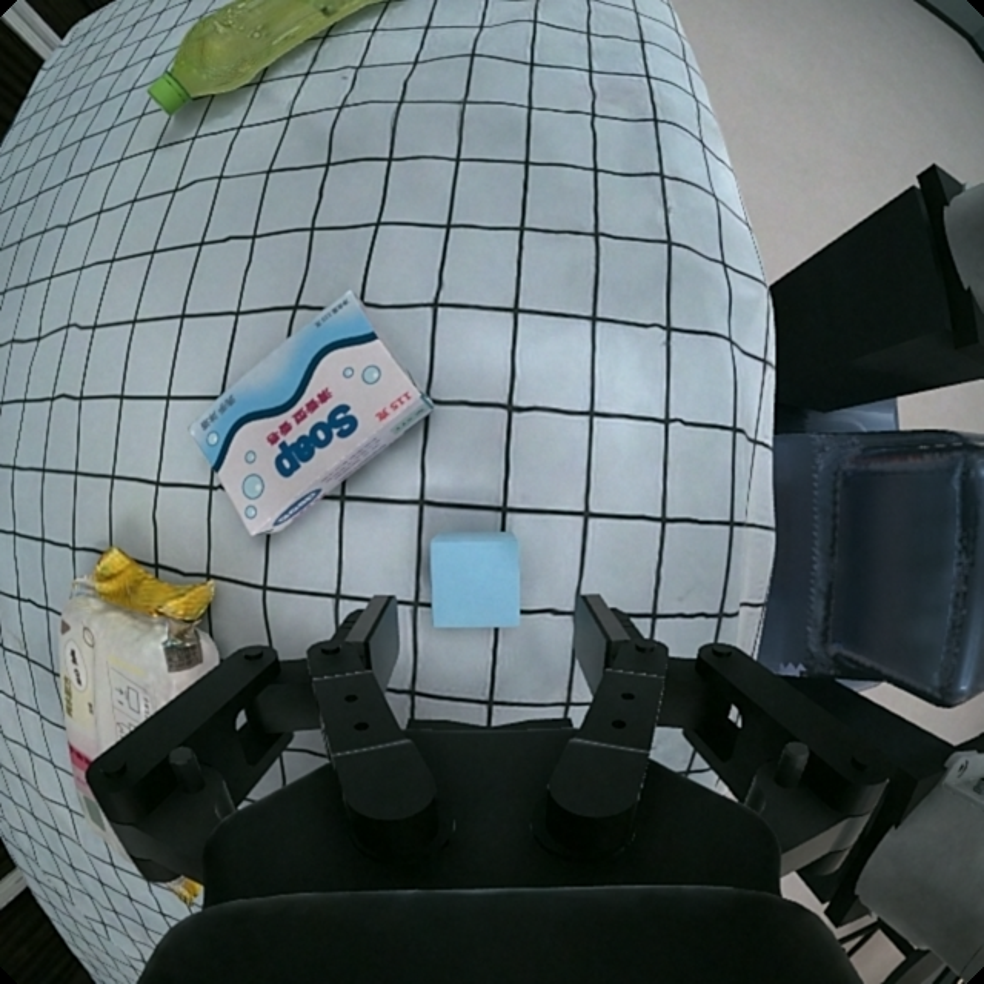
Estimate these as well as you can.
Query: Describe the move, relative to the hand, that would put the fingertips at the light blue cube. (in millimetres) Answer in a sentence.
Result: You'd move 5 mm to the left, 10 mm up and 37 mm forward.
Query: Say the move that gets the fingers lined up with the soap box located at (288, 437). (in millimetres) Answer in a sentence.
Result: Jog 83 mm to the left and 60 mm up.
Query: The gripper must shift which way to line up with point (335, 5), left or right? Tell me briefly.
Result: Left, no doubt.
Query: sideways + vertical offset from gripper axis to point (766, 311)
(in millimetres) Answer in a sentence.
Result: I'd say 164 mm to the right and 135 mm up.
